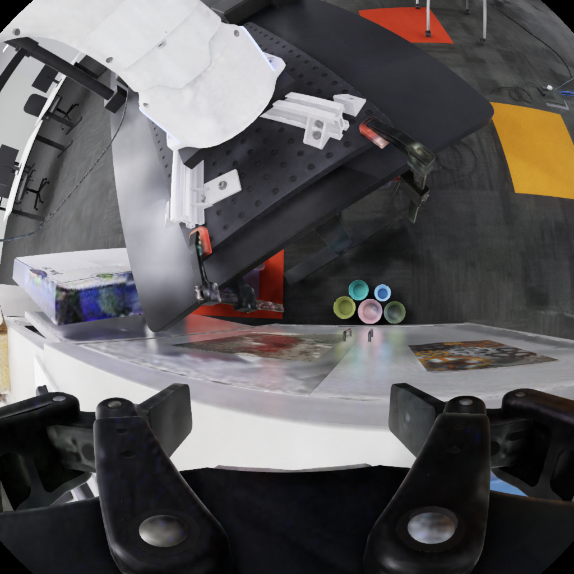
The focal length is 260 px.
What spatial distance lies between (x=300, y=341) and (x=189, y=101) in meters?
0.51

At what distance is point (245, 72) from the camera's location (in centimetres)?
20.8

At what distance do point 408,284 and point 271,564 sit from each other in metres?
1.20

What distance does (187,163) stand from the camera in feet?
0.94

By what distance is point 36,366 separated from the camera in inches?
12.84

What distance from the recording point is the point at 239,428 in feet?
0.55

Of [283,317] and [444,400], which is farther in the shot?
[283,317]

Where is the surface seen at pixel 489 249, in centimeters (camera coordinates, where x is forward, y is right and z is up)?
(95.0, 92.5, 17.3)

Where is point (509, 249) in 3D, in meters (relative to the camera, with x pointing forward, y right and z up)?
(0.909, 1.032, 0.173)

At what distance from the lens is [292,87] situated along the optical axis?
0.25 meters

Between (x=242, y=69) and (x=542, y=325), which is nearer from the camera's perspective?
(x=242, y=69)

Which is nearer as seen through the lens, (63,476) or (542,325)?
(63,476)

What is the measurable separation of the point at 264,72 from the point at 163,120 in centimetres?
12.6

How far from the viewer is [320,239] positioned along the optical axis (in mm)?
1250

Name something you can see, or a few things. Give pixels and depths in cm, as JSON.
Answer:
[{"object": "green bowl", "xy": [398, 311], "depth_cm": 108.9}, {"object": "yellow-green bowl", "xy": [347, 309], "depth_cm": 117.5}, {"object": "pink bowl", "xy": [373, 310], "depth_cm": 113.2}]

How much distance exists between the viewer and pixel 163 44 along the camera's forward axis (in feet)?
0.45

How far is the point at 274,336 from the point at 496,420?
0.67m

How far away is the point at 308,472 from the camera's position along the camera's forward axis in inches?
1.50
